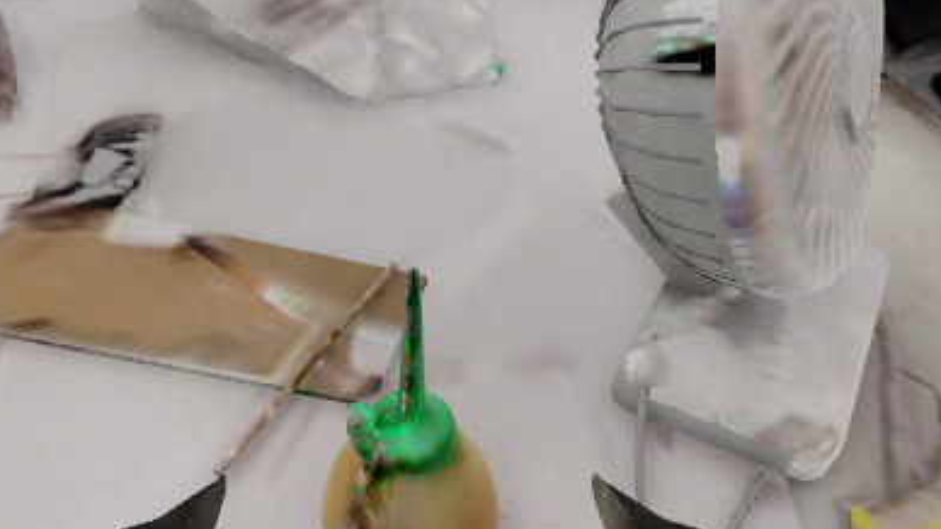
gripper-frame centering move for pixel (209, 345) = 9.3 centimetres left, 2.3 centimetres down
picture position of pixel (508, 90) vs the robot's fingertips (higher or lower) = Higher
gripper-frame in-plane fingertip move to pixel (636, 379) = 9.6 centimetres right, 2.4 centimetres down
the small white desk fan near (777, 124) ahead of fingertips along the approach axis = 5.1 centimetres
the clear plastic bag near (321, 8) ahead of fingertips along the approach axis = 37.3 centimetres
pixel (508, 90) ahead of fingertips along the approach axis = 37.5 centimetres
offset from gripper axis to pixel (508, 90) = 7.4 centimetres right, 9.6 centimetres up
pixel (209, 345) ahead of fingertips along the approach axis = 15.8 centimetres
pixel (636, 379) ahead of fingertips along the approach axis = 11.9 centimetres
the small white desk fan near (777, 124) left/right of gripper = Right
